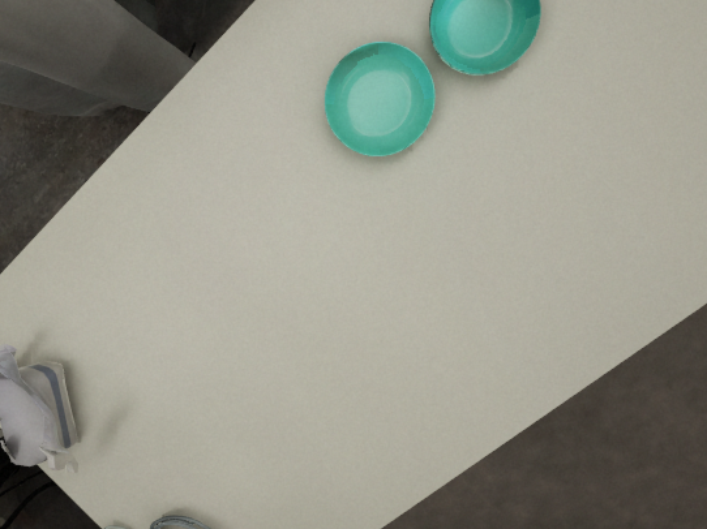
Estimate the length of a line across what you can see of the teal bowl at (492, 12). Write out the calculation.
Actual size ≈ 14.0 cm
Edge pixels: (429, 22), (540, 22)
Size in the image = 540 − 429 = 111 px
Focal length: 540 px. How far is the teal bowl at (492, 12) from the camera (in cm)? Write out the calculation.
Depth = focal length × actual size ÷ size in the image = 540 × 14.0 ÷ 111 = 68.1 cm
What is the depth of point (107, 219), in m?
0.866
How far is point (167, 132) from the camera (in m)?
0.824
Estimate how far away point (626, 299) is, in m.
0.796
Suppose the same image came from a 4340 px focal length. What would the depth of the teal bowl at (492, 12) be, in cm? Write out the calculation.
Depth = focal length × actual size ÷ size in the image = 4340 × 14.0 ÷ 111 = 547.4 cm
